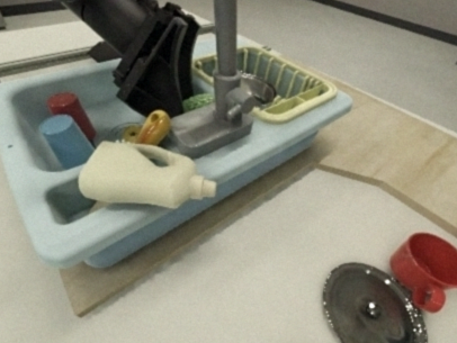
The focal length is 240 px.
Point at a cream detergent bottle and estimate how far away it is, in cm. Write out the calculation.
Pixel: (107, 178)
Endpoints: (82, 169), (208, 180)
Size in the image = sqrt((208 - 82)^2 + (180 - 169)^2) = 126 px
Real size: about 9.2 cm
Distance from the camera = focal length * real size / size in the image = 240 * 9.2 / 126 = 17.5 cm
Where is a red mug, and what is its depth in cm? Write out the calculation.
Pixel: (423, 263)
Endpoints: (409, 288), (452, 245)
Size in the image = sqrt((452 - 409)^2 + (288 - 245)^2) = 61 px
Real size: about 6.5 cm
Distance from the camera = focal length * real size / size in the image = 240 * 6.5 / 61 = 25.6 cm
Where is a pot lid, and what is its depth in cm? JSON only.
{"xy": [366, 312], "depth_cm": 23.7}
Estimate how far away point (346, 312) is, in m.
0.237
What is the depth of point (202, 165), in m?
0.222
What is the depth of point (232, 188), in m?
0.297
